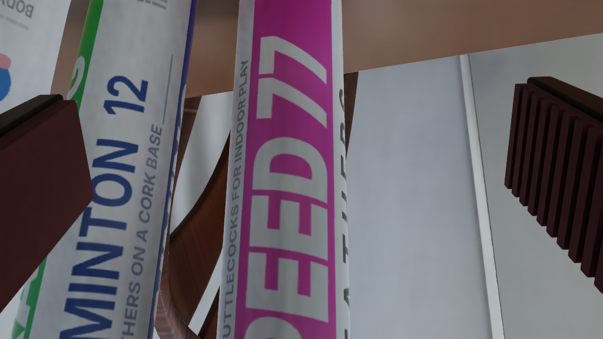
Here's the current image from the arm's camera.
[request] Give the depth of the spot at column 295, row 323 relative to the camera. Measure in cm. Return JSON.
[reply] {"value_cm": 25.6}
[request] How much depth separates the spot at column 86, row 192 from the spot at column 590, row 19? Measure in cm. Return JSON.
[reply] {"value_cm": 30.2}
[request] How far does the spot at column 577, row 229 lie from the point of view of this shot? Measure in cm. Return JSON.
[reply] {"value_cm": 8.4}
[request] Which would the camera see as farther away: the spot at column 579, row 150 or the spot at column 546, row 235? Return JSON.
[reply] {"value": "spot at column 546, row 235"}
[request] Along the viewing direction, how far away is the spot at column 492, row 160? Measure in cm. Return JSON.
[reply] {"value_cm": 137.2}
[request] How far is the spot at column 590, row 19 from the spot at column 492, row 160? Measure in cm. Return JSON.
[reply] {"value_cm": 99.8}
